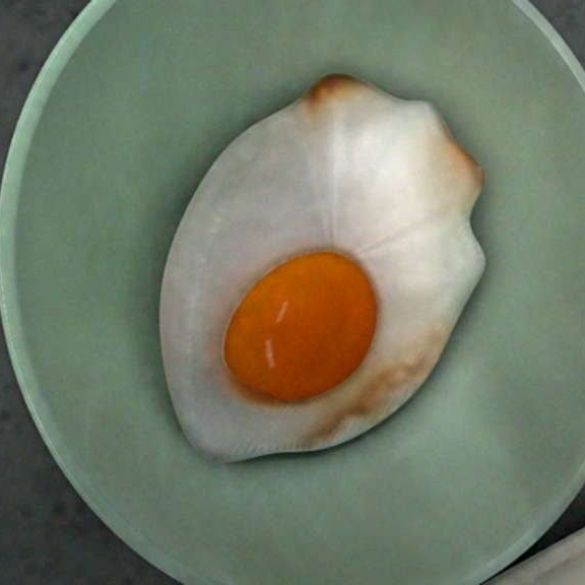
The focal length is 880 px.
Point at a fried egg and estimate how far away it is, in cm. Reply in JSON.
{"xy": [379, 270], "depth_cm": 21.2}
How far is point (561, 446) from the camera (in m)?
0.190
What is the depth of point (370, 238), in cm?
21.1
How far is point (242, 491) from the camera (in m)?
0.191
